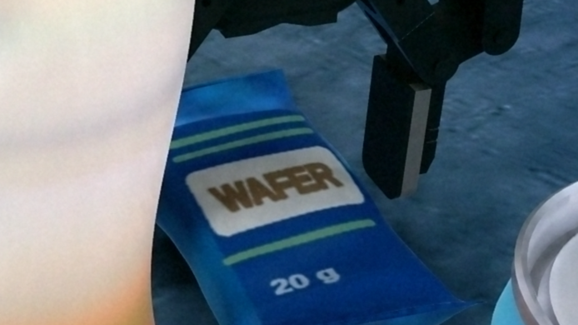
Which one's further back, pixel <135, 135> or the blue snack packet @ <320, 280>?

the blue snack packet @ <320, 280>

Estimate how far from the lens pixel <46, 74> is. (Unit: cm)

21.3 cm

Which is the more faraway one, pixel <266, 107> or pixel <535, 312>?

pixel <266, 107>

How much extra depth does pixel <448, 237> have over pixel <298, 23> in cm?

6.0 cm

What's the straight distance from pixel <286, 292> over to the blue snack packet @ <320, 280> in cm?

1.0 cm

